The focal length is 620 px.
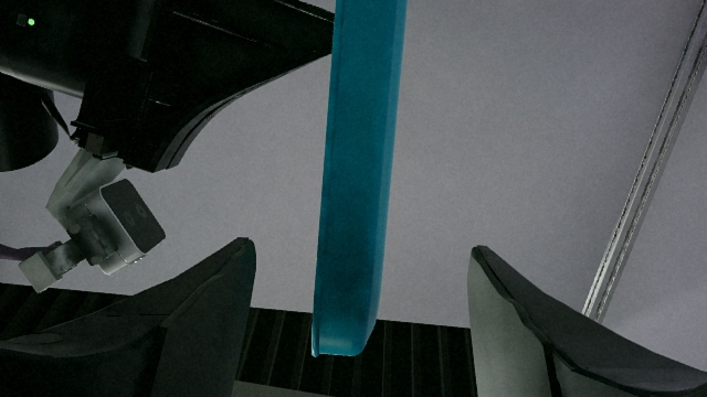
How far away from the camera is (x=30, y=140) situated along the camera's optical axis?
1.136ft

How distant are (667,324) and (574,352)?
83.6 cm

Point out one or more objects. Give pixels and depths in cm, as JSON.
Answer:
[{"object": "teal tray", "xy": [351, 245], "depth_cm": 13.0}]

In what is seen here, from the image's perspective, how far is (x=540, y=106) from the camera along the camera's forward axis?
2.796 ft

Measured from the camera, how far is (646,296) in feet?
2.874

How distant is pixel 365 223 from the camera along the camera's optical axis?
0.129 m

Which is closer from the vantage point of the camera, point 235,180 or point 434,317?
point 235,180

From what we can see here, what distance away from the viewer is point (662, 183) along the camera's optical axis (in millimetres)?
865

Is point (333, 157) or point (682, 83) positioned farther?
point (682, 83)

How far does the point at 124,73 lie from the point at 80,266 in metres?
0.876

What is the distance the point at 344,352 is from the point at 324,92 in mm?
743

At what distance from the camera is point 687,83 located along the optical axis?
0.801 meters

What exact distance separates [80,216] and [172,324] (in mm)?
246

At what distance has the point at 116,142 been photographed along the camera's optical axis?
0.929 ft

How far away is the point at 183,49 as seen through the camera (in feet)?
0.971

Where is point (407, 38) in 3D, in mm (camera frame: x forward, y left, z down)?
(812, -71, -212)

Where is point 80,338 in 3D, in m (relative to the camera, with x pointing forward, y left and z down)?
(0.078, 0.035, 0.018)

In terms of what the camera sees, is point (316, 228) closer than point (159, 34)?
No
